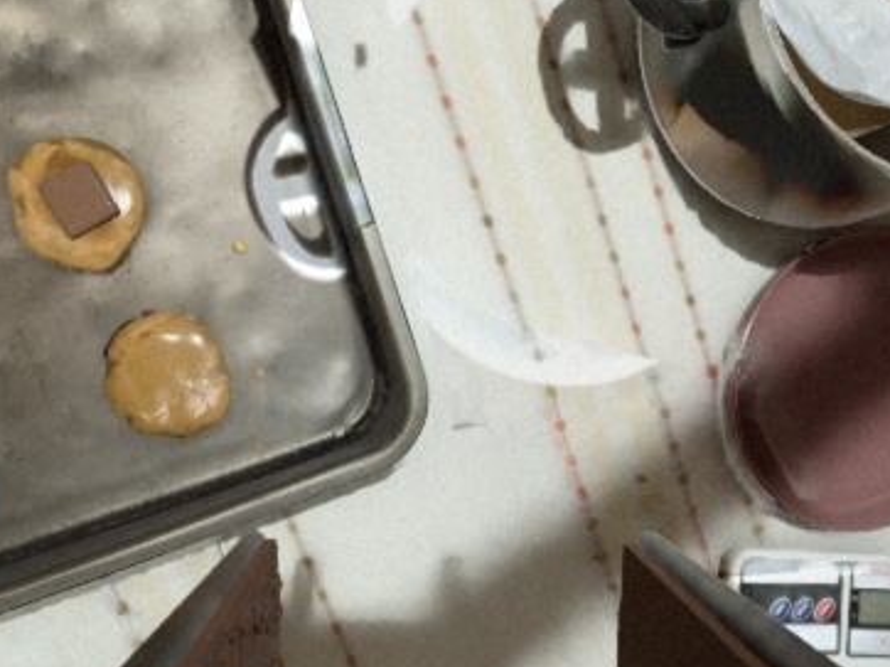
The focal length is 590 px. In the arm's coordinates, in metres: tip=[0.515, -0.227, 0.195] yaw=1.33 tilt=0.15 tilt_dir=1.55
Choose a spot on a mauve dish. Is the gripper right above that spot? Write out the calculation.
Mauve dish: pixel (819, 412)
Spot straight below the gripper: (361, 435)
Gap right in the image ≈ 0.284 m
Gap up in the image ≈ 0.007 m
Image right, in the arm's axes = (cos(yaw), sin(yaw)) = (cos(1.33), sin(1.33)) = (0.238, 0.971)
Image up, in the arm's axes = (-sin(yaw), cos(yaw)) = (-0.971, 0.238)
Move = gap right * image right + gap up * image up = 0.284 * (0.238, 0.971) + 0.007 * (-0.971, 0.238) = (0.061, 0.277) m
Goal = tip + move = (0.515, -0.227) + (0.061, 0.277) = (0.576, 0.050) m
Distance to move = sqrt(0.061^2 + 0.277^2) = 0.284 m
Lined up (within 0.02 m)? 0.284 >= 0.02, so no
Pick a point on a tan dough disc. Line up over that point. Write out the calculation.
Tan dough disc: pixel (99, 212)
Spot straight below the gripper: (361, 435)
Gap right in the image ≈ -0.123 m
Gap up in the image ≈ 0.111 m
Image right, in the arm's axes = (cos(yaw), sin(yaw)) = (cos(1.33), sin(1.33)) = (0.238, 0.971)
Image up, in the arm's axes = (-sin(yaw), cos(yaw)) = (-0.971, 0.238)
Move = gap right * image right + gap up * image up = -0.123 * (0.238, 0.971) + 0.111 * (-0.971, 0.238) = (-0.137, -0.093) m
Goal = tip + move = (0.515, -0.227) + (-0.137, -0.093) = (0.378, -0.320) m
Distance to move = sqrt((-0.137)^2 + (-0.093)^2) = 0.166 m
Already lined up (within 0.02 m)? 0.166 >= 0.02, so no
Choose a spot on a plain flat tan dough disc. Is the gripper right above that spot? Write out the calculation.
Plain flat tan dough disc: pixel (188, 377)
Spot straight below the gripper: (361, 435)
Gap right in the image ≈ -0.087 m
Gap up in the image ≈ 0.032 m
Image right, in the arm's axes = (cos(yaw), sin(yaw)) = (cos(1.33), sin(1.33)) = (0.238, 0.971)
Image up, in the arm's axes = (-sin(yaw), cos(yaw)) = (-0.971, 0.238)
Move = gap right * image right + gap up * image up = -0.087 * (0.238, 0.971) + 0.032 * (-0.971, 0.238) = (-0.052, -0.077) m
Goal = tip + move = (0.515, -0.227) + (-0.052, -0.077) = (0.463, -0.304) m
Distance to move = sqrt((-0.052)^2 + (-0.077)^2) = 0.093 m
Lined up (within 0.02 m)? 0.093 >= 0.02, so no
